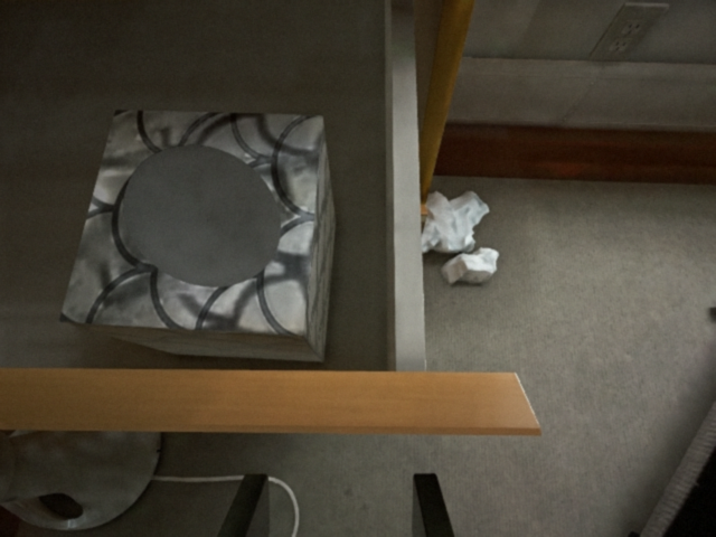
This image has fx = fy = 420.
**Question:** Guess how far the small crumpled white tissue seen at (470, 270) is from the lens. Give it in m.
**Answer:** 0.834 m

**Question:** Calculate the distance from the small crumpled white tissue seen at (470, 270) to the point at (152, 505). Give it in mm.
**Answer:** 734 mm

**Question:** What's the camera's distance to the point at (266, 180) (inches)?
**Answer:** 7.9 in

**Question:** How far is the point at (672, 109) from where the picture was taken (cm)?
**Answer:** 94.2 cm

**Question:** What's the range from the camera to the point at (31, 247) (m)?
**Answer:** 0.326 m

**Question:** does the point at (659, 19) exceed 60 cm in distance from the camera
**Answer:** Yes

